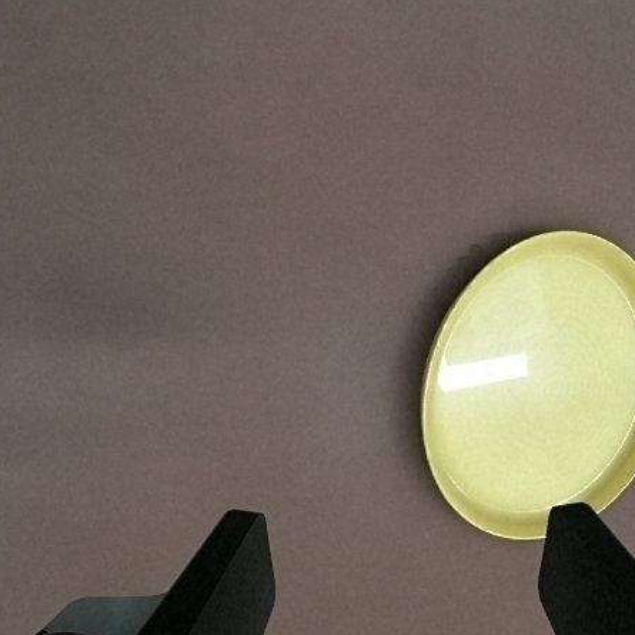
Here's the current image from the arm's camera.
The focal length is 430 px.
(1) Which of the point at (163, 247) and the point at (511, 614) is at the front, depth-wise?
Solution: point at (163, 247)
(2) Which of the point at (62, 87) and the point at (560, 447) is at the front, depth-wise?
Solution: point at (62, 87)
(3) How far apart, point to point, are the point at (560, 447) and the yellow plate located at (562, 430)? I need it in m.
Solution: 0.011
